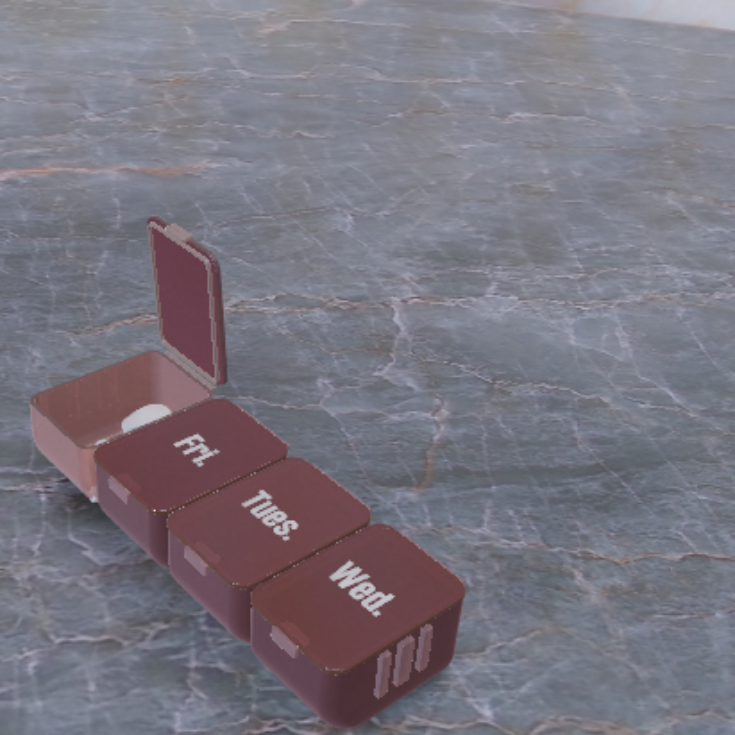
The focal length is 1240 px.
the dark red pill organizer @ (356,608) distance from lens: 24.4 centimeters.
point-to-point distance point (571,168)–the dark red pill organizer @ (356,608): 28.4 centimeters.
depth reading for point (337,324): 37.7 centimeters.
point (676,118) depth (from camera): 53.7 centimeters.
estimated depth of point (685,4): 65.1 centimeters.
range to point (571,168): 48.5 centimeters.
